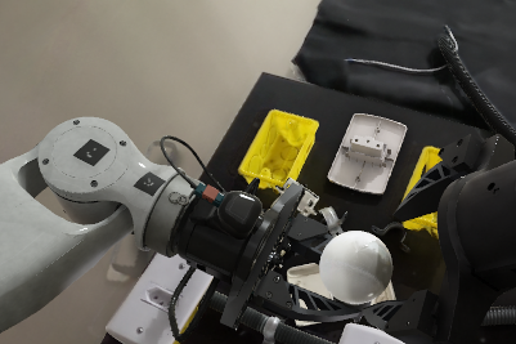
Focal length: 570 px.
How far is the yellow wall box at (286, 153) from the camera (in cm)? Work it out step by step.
Physical span ~ 7.3 cm
Endpoints: (255, 138), (304, 163)
Apparent span = sqrt((304 - 255)**2 + (163 - 138)**2) = 55 px
Distance = focal length * physical span / apparent span = 570 * 7.3 / 55 = 75.7 cm
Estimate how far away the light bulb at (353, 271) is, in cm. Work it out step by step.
Physical span ~ 5.8 cm
Endpoints: (332, 294), (383, 242)
Apparent span = sqrt((383 - 332)**2 + (294 - 242)**2) = 73 px
Distance = focal length * physical span / apparent span = 570 * 5.8 / 73 = 45.3 cm
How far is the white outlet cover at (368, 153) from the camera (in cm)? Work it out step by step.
Physical span ~ 7.8 cm
Endpoints: (341, 143), (394, 163)
Apparent span = sqrt((394 - 341)**2 + (163 - 143)**2) = 57 px
Distance = focal length * physical span / apparent span = 570 * 7.8 / 57 = 78.0 cm
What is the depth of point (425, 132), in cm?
78.4
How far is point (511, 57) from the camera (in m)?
0.873
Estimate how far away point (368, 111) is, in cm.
80.7
